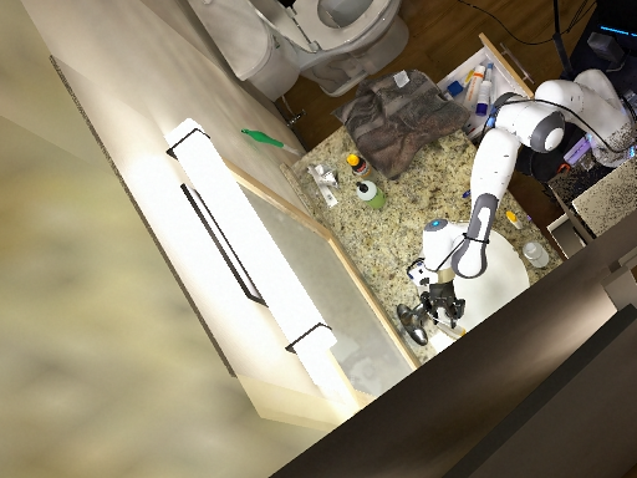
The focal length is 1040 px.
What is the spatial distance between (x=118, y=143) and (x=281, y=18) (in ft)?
7.31

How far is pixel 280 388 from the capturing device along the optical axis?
6.298ft

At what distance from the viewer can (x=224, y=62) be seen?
13.549ft

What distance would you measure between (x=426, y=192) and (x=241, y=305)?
4.937ft

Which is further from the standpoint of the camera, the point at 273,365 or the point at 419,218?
the point at 419,218

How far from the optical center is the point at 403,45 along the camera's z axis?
4.54 metres

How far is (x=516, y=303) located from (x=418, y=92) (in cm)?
197.4

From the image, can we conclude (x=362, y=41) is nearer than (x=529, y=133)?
No

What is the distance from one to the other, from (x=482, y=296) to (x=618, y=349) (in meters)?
1.39

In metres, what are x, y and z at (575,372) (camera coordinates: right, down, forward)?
(0.485, 0.253, 1.960)

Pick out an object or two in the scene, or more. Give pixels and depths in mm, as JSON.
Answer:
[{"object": "drawer", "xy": [511, 85], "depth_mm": 3520}, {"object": "toilet lid", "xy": [281, 16], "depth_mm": 4185}, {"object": "toilet seat", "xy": [322, 36], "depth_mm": 4220}, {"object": "towel", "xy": [393, 125], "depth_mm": 3497}]

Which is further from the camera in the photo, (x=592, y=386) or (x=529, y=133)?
(x=529, y=133)

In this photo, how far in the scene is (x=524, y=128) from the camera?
2.77 m

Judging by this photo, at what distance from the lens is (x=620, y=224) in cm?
159.7

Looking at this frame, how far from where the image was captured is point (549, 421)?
211.1cm

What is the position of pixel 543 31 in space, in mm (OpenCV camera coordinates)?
(937, -864, 4329)

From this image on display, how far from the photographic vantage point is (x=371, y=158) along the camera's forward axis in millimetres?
3519

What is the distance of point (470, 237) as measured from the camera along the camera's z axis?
284.0 centimetres
